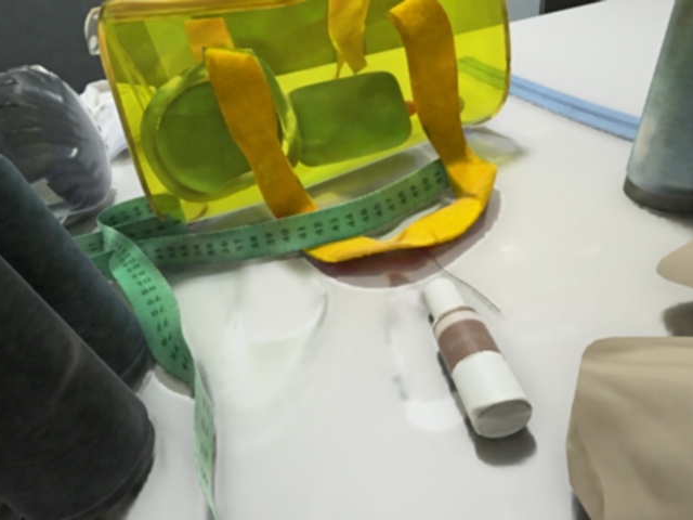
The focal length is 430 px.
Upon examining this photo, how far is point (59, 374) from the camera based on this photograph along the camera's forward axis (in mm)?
130

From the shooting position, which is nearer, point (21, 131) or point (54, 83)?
point (21, 131)

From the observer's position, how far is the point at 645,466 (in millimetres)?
93

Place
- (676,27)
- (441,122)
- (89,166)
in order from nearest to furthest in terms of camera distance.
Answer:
1. (676,27)
2. (441,122)
3. (89,166)

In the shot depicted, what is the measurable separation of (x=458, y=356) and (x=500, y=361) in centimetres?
1.4

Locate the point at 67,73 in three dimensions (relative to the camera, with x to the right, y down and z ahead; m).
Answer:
(-0.892, -0.598, 1.347)

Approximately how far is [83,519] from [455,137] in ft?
0.89

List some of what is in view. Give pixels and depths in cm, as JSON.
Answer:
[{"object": "light blue zipper", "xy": [520, 85], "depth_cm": 40.9}, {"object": "green tape measure", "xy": [135, 251], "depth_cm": 25.4}]

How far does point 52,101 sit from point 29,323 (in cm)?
27.8

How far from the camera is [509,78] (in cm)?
31.0

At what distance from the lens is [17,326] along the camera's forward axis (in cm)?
12.0

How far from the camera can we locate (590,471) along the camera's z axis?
0.10 meters

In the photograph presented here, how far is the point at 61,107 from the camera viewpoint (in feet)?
1.09

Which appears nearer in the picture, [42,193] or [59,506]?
[59,506]

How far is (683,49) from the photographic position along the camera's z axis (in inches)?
7.38

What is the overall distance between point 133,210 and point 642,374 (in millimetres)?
333

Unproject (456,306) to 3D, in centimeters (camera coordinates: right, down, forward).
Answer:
(4.5, 1.9, 17.4)

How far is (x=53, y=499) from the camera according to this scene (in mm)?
137
